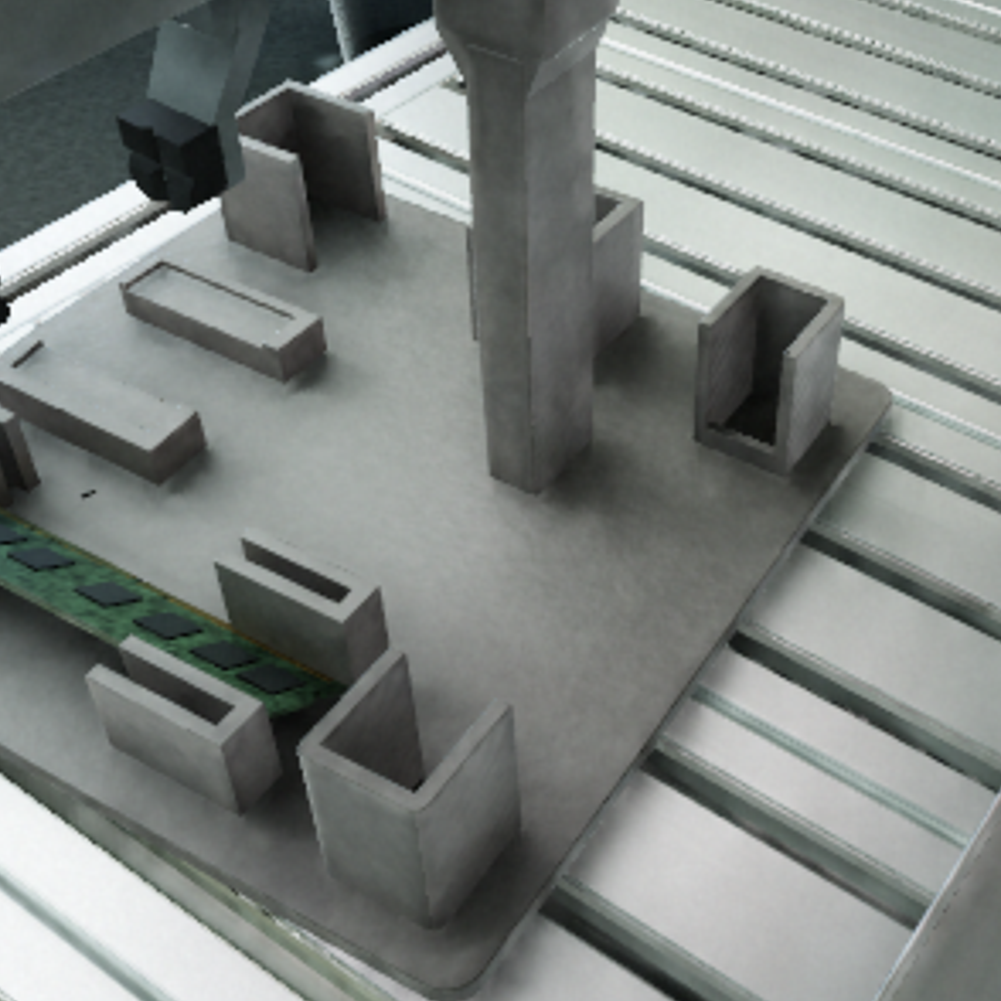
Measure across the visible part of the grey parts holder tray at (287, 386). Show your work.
Actual size ≈ 19.4 cm
Opposite edges: (68, 793), (602, 40)
Size in the image = √((602 - 68)² + (793 - 40)²) = 923 px
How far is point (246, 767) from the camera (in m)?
0.312
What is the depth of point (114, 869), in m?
0.313
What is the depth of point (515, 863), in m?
0.311
